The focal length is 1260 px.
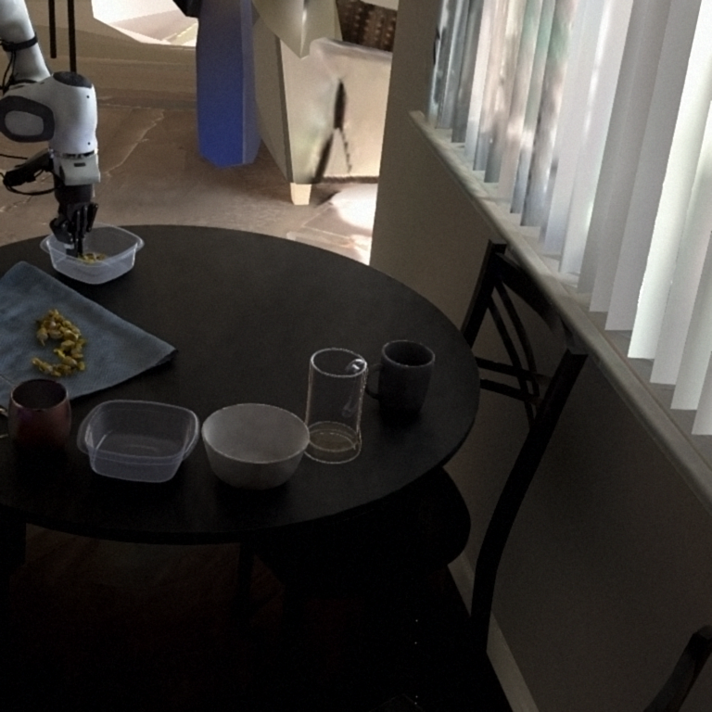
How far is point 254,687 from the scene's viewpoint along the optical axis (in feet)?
8.35

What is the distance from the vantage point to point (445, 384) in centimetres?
219.6

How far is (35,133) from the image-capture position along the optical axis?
2.25 m

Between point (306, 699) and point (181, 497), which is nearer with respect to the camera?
point (181, 497)

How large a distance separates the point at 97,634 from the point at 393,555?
86.8 centimetres

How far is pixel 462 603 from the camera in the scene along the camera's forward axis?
2826mm

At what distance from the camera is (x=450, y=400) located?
214.9 centimetres

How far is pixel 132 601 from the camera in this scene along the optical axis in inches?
107.67

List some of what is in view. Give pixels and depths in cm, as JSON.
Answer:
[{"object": "white bowl", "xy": [245, 442], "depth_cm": 194.2}, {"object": "empty clear plastic container", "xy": [158, 452], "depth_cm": 192.6}, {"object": "grey mug", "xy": [404, 391], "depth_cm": 204.5}, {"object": "clear glass mug", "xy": [333, 445], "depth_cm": 193.3}, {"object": "chair", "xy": [529, 460], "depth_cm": 215.3}, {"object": "reddish mug", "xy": [42, 406], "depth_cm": 192.1}]

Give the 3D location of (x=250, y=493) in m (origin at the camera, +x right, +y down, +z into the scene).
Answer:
(-0.156, 0.204, 1.860)

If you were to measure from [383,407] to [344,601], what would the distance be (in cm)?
85.2

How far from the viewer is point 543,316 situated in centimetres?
230.5

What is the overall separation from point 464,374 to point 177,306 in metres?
0.55

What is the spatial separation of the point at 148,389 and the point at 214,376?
119mm

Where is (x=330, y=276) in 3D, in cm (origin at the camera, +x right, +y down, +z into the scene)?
(-5.1, -15.9, 252.2)

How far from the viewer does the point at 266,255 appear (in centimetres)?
257.8

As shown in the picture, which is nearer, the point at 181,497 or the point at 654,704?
the point at 654,704

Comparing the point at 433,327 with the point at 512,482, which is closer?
the point at 512,482
